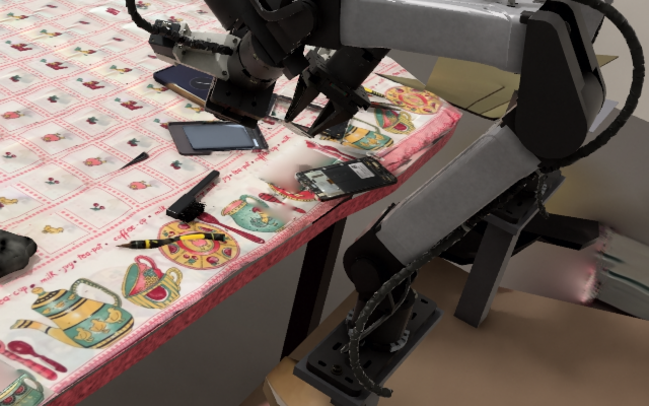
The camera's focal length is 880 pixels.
Estimate, in the real 3D scene, the distance from the black cleaning brush located at <183, 211> to the rectangular phone component located at <209, 144>. Report lengths in centimetres. A rough figure will do. Leave out the unit.
19
The surface at <575, 12> is how far from the surface at <337, 95>? Report lengths in centimetres. A rough figure will do. Leave out the unit.
47
Which is closest to the camera between the black cleaning brush located at <183, 211> and the surface at <482, 0>?
surface at <482, 0>
I need to know: is the surface at <345, 191> nearer the camera than the surface at <575, 12> is? Reply YES or NO.
NO
Compute the norm of the vector from the surface at <344, 76> to the surface at <381, 334>. Report lengths in centimetres. A rough figure will do. Leave out the unit.
39
I'd like the distance from the camera to the rectangular phone component located at <209, 144>. Report lengths in centimetres. A rough figure will do. Leave out the unit.
131
